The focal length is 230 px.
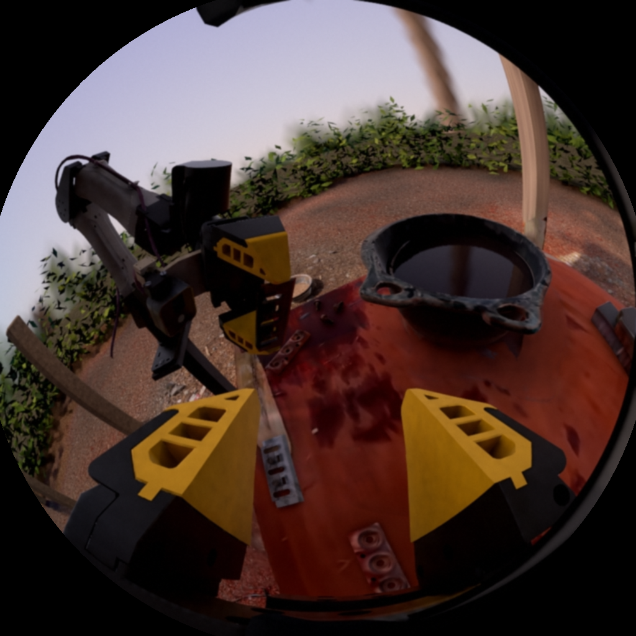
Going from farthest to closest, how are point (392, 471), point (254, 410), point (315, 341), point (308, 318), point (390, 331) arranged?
point (308, 318) > point (315, 341) > point (390, 331) > point (392, 471) > point (254, 410)

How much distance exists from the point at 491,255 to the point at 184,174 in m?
0.402

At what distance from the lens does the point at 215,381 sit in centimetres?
53.2

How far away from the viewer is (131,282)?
1.057 feet

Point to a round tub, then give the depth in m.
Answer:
(464, 294), 0.216 m

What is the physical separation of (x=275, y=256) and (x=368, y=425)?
18.4cm

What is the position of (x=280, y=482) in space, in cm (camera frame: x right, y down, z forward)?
(-3.8, 16.6, 19.0)

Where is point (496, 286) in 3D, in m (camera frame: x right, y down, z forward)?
(0.205, -0.037, 0.207)

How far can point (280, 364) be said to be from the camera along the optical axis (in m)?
0.317

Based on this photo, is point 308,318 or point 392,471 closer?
point 392,471

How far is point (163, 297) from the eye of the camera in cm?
16.7

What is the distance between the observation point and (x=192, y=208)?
0.708ft

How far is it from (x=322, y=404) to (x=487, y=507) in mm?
234

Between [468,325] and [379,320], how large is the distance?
0.459 feet

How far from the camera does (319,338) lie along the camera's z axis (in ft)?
1.092

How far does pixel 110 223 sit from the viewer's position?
277 millimetres

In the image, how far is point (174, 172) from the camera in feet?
0.635

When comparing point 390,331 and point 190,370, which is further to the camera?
point 190,370

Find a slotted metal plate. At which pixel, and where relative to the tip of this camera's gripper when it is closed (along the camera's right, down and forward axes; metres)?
(267, 314), offset (-0.045, -0.036, 0.084)
